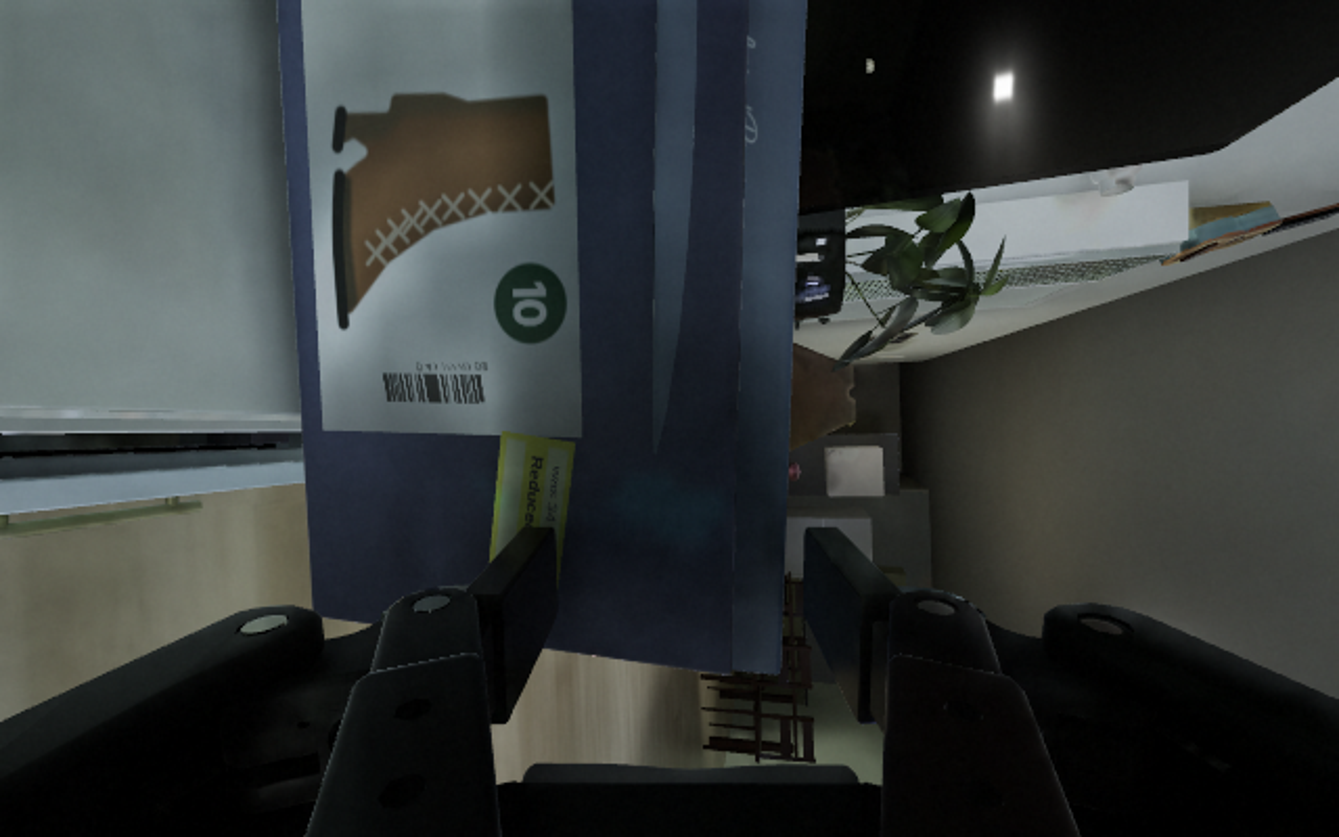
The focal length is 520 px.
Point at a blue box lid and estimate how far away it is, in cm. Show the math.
Pixel: (768, 360)
Endpoints: (741, 335), (792, 337)
Apparent span = sqrt((792 - 741)^2 + (337 - 335)^2) = 51 px
Real span ≈ 1.2 cm
Depth = focal length * real span / apparent span = 520 * 1.2 / 51 = 12.2 cm
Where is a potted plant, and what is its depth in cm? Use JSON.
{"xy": [829, 289], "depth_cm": 81.3}
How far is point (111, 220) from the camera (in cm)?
10.5
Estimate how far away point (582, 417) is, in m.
0.125
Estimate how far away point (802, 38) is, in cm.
11.0
